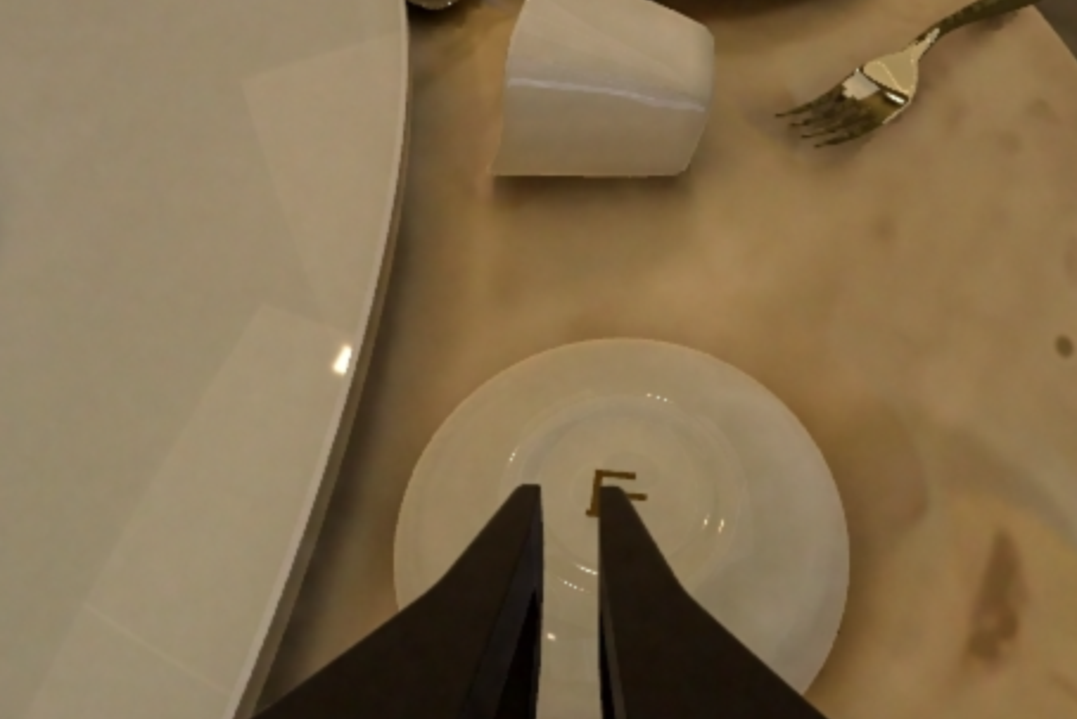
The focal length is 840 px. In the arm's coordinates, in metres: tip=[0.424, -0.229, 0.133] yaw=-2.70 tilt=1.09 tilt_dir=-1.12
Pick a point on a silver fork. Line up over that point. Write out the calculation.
Silver fork: pixel (881, 98)
Spot straight below the gripper: (585, 611)
Offset right in the image ≈ 0.112 m
Offset up in the image ≈ 0.198 m
Image right, in the arm's axes = (cos(yaw), sin(yaw)) = (cos(-2.70), sin(-2.70)) = (-0.904, -0.427)
Image up, in the arm's axes = (-sin(yaw), cos(yaw)) = (0.427, -0.904)
Move = offset right × image right + offset up × image up = 0.112 × (-0.904, -0.427) + 0.198 × (0.427, -0.904) = (-0.017, -0.227) m
Target = tip + move = (0.424, -0.229) + (-0.017, -0.227) = (0.407, -0.456) m
Length of the move = √((-0.017)² + (-0.227)²) = 0.228 m
Already lined up (within 0.02 m)? 0.228 ≥ 0.02, so no
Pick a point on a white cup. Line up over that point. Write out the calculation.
White cup: pixel (629, 100)
Spot straight below the gripper: (585, 611)
Offset right in the image ≈ 0.012 m
Offset up in the image ≈ 0.150 m
Image right, in the arm's axes = (cos(yaw), sin(yaw)) = (cos(-2.70), sin(-2.70)) = (-0.904, -0.427)
Image up, in the arm's axes = (-sin(yaw), cos(yaw)) = (0.427, -0.904)
Move = offset right × image right + offset up × image up = 0.012 × (-0.904, -0.427) + 0.150 × (0.427, -0.904) = (0.053, -0.141) m
Target = tip + move = (0.424, -0.229) + (0.053, -0.141) = (0.477, -0.370) m
Length of the move = √(0.053² + (-0.141)²) = 0.151 m
Already lined up (within 0.02 m)? 0.151 ≥ 0.02, so no
